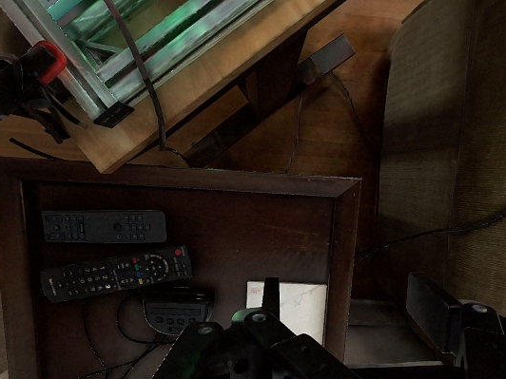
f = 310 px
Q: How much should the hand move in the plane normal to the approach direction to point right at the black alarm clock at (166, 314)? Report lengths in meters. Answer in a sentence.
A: The gripper should go 0.189 m to the left and 0.158 m down.
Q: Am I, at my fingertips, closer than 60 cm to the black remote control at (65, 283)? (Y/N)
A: Y
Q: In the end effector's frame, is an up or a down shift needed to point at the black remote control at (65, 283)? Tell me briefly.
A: Move the gripper down.
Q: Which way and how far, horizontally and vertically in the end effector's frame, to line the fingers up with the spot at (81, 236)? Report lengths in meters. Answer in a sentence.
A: The gripper should go 0.308 m to the left and 0.048 m down.
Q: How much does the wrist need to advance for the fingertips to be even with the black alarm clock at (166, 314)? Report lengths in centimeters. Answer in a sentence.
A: Moving straight along its axis, the tool tip reaches the level of the black alarm clock at (166, 314) after 25.4 cm.
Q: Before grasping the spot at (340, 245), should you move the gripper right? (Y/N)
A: Y
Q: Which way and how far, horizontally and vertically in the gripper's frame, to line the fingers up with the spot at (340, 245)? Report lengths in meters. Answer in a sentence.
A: Move the gripper 0.063 m to the right and 0.068 m down.
